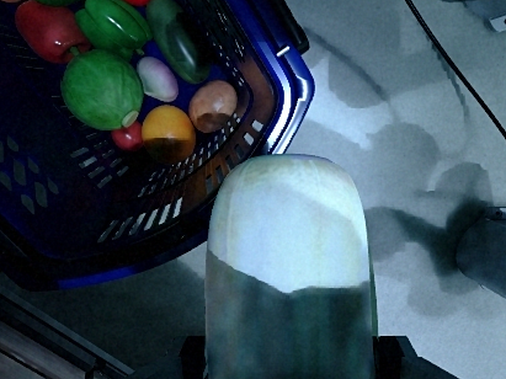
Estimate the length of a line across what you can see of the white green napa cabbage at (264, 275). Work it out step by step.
True span ≈ 6.2 cm
Endpoints: (205, 275), (374, 275)
Span in pixels = 374 - 205 = 169 px
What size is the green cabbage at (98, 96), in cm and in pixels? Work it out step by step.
True span ≈ 10.3 cm
Endpoints: (85, 124), (119, 55)
Span in pixels = √((119 - 85)² + (124 - 55)²) = 77 px
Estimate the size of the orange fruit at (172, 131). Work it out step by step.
True span ≈ 7.8 cm
Endpoints: (144, 146), (191, 122)
Span in pixels = √((191 - 144)² + (146 - 122)²) = 53 px
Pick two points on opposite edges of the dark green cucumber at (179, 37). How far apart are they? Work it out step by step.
True span ≈ 5.9 cm
Endpoints: (160, 49), (196, 28)
Span in pixels = √((196 - 160)² + (49 - 28)²) = 42 px
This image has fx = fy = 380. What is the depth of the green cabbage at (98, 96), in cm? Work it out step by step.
Distance from the camera = focal length · true span / span in pixels = 380 · 10.3 / 77 = 50.8 cm
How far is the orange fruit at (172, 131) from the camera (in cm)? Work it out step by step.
Distance from the camera = focal length · true span / span in pixels = 380 · 7.8 / 53 = 55.9 cm
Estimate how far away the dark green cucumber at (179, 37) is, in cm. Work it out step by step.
Distance from the camera = focal length · true span / span in pixels = 380 · 5.9 / 42 = 53.4 cm
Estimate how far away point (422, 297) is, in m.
0.809
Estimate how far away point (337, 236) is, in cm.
12.4
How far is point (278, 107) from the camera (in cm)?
31.4
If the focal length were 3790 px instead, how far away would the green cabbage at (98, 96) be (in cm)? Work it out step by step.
Distance from the camera = focal length · true span / span in pixels = 3790 · 10.3 / 77 = 507.0 cm
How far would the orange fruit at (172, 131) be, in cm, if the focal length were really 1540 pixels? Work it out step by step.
Distance from the camera = focal length · true span / span in pixels = 1540 · 7.8 / 53 = 226.6 cm
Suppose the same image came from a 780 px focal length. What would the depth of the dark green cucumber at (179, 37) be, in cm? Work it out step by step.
Distance from the camera = focal length · true span / span in pixels = 780 · 5.9 / 42 = 109.6 cm
